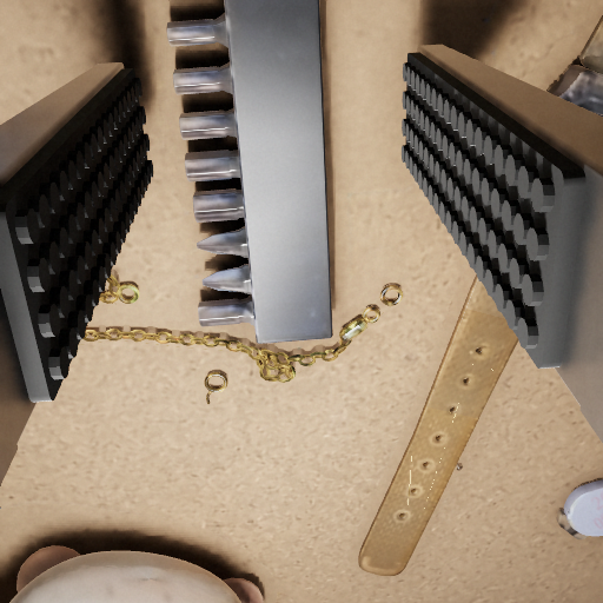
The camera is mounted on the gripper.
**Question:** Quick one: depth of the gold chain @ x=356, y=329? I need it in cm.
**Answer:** 16.7 cm

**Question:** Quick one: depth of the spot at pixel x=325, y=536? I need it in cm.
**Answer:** 20.0 cm

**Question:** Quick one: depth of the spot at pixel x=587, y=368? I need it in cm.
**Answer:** 6.5 cm

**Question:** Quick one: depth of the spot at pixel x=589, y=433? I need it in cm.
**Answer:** 18.9 cm

